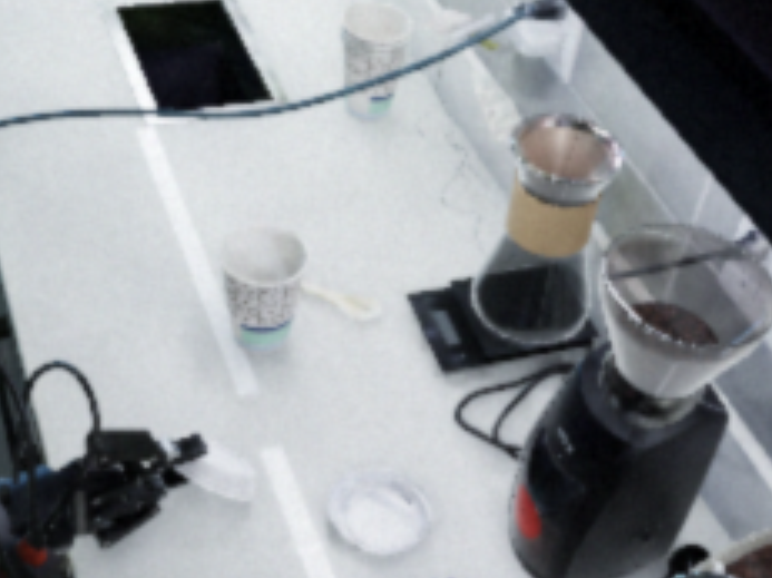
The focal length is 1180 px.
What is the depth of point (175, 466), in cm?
100.1
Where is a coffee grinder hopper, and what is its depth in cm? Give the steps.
Location: (716, 272)
Edges: (608, 244), (771, 325)
Size in pixels = √((771 − 608)² + (325 − 244)²) = 182 px
Actual size ≈ 13.7 cm
Distance = focal length × actual size / size in pixels = 1180 × 13.7 / 182 = 88.8 cm
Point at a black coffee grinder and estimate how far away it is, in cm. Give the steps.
Location: (616, 446)
Edges: (543, 411), (705, 480)
Size in pixels = √((705 − 543)² + (480 − 411)²) = 176 px
Actual size ≈ 15.3 cm
Distance = focal length × actual size / size in pixels = 1180 × 15.3 / 176 = 102.6 cm
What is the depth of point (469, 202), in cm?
145.0
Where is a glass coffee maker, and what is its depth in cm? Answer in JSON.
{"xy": [553, 285], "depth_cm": 121.6}
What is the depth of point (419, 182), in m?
1.461
